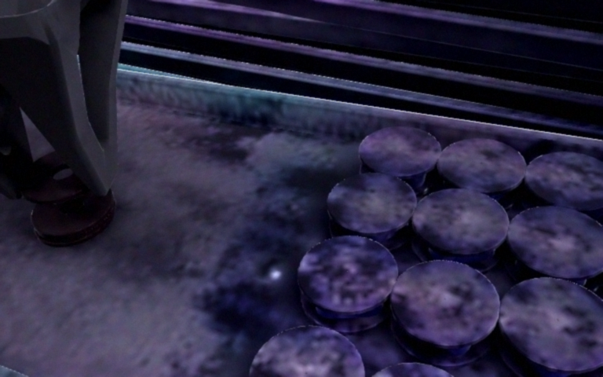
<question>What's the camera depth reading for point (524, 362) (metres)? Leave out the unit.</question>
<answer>0.16</answer>
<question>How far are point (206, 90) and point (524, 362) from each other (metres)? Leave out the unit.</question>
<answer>0.17</answer>
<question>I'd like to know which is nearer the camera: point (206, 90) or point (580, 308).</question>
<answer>point (580, 308)</answer>
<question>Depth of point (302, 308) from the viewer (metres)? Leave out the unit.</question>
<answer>0.18</answer>
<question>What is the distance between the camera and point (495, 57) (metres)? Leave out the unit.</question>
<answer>0.23</answer>
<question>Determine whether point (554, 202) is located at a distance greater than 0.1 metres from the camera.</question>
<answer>Yes</answer>
